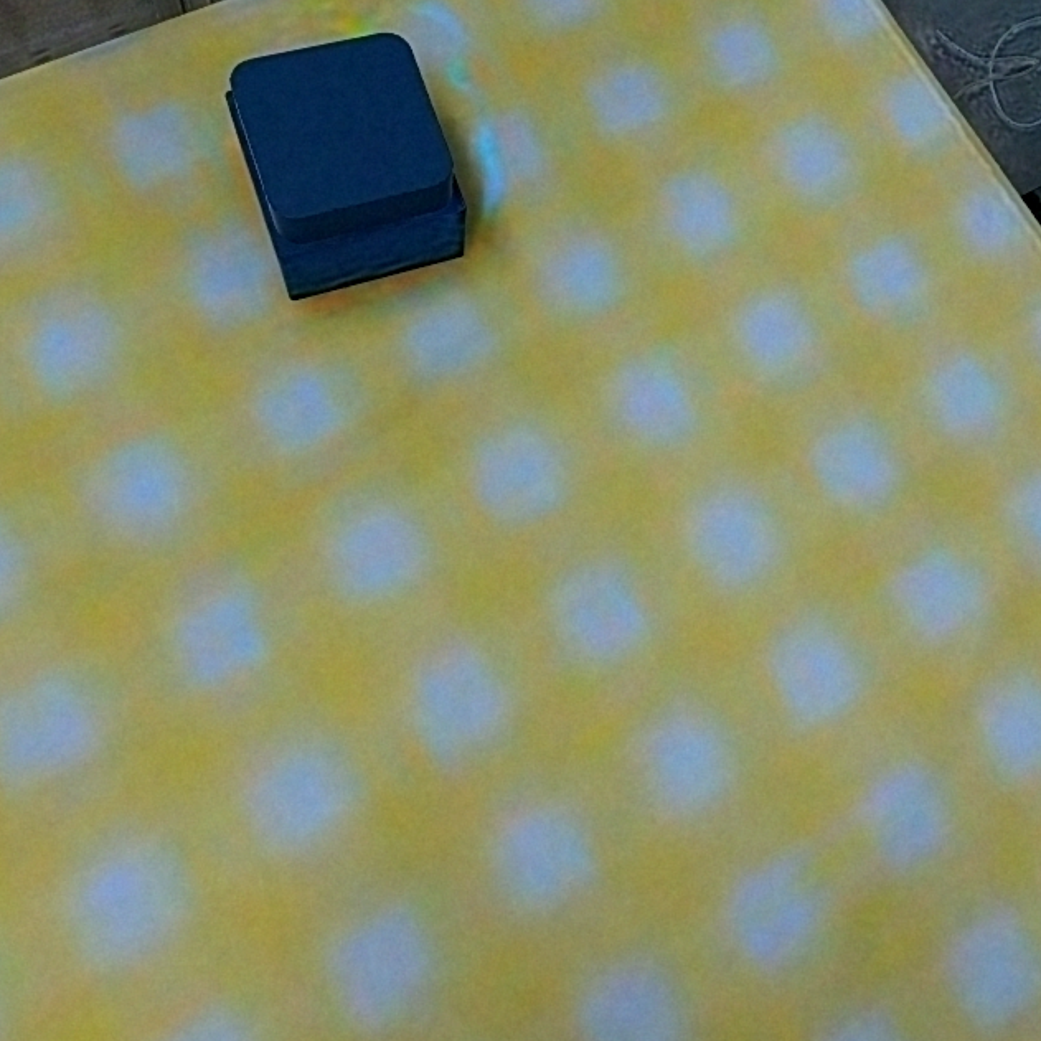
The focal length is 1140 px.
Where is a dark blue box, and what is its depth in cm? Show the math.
Location: (375, 167)
Opposite edges: (314, 46), (383, 277)
Apparent size = √((383 - 314)² + (277 - 46)²) = 241 px
True size ≈ 8.0 cm
Distance = focal length × true size / apparent size = 1140 × 8.0 / 241 = 37.8 cm
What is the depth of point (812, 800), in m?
0.390
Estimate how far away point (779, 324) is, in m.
0.443
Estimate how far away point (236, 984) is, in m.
0.340
